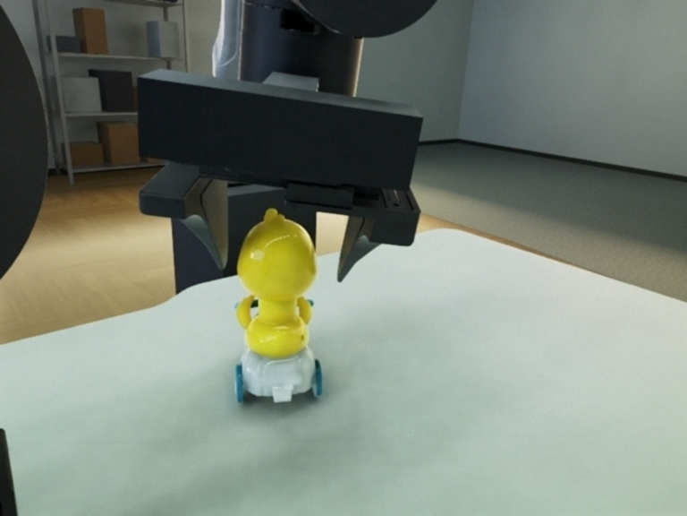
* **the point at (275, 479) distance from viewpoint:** 28 centimetres
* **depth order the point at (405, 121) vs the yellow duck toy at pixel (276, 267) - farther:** The yellow duck toy at pixel (276, 267)
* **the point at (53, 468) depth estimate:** 28 centimetres
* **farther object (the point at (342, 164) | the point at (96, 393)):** The point at (96, 393)
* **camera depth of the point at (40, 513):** 26 centimetres
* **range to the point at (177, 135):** 17 centimetres
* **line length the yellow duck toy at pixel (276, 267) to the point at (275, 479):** 12 centimetres
